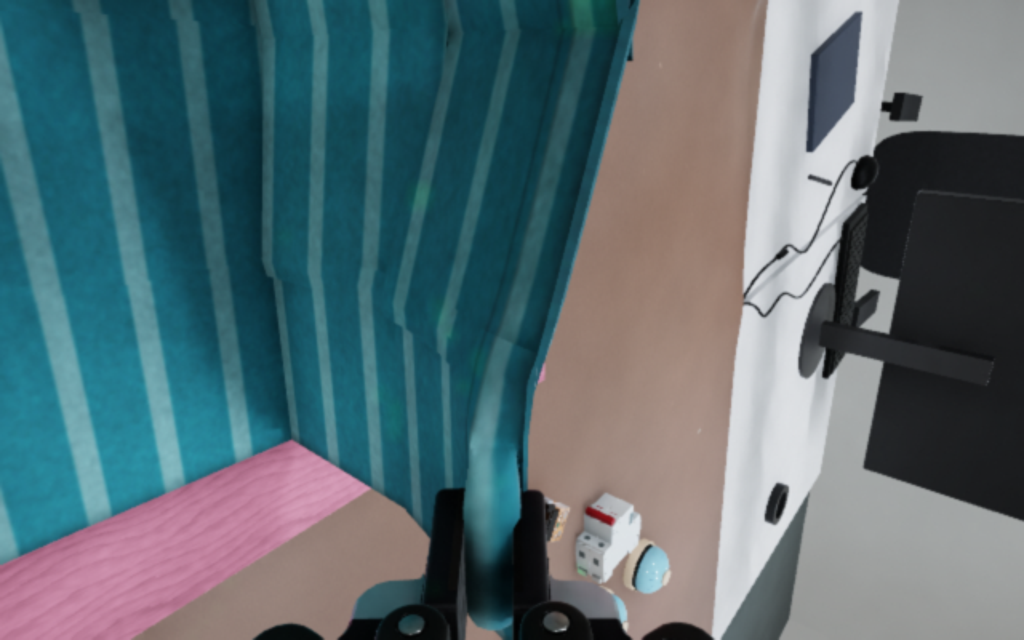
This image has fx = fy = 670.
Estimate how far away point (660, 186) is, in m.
0.684
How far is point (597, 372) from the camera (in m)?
0.670
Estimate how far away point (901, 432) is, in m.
1.343
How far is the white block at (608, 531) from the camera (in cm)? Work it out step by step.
Physical span ≈ 8.7 cm
Endpoints: (588, 574), (624, 501)
Span in pixels = √((624 − 588)² + (574 − 501)²) = 81 px
Distance from the camera = focal length × physical span / span in pixels = 670 × 8.7 / 81 = 72.0 cm
